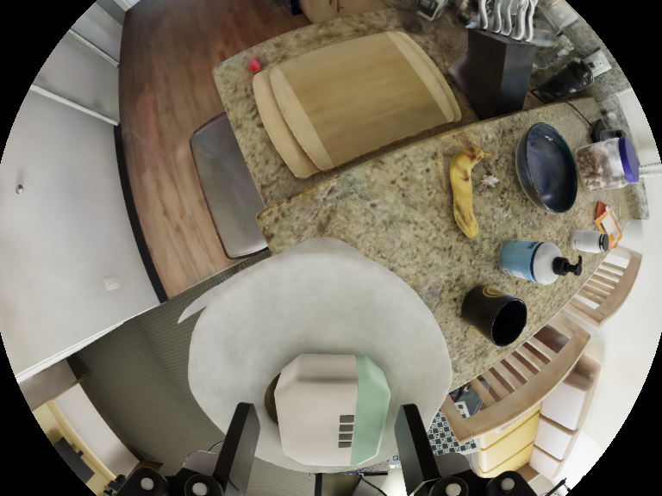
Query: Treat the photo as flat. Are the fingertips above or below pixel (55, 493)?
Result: above
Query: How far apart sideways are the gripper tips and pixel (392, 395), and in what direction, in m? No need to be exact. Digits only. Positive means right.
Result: 0.03
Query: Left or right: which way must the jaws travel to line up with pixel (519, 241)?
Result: right
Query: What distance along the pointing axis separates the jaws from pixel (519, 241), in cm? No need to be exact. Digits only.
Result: 25
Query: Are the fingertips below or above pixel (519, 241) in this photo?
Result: below
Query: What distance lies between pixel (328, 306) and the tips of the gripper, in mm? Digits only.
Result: 49
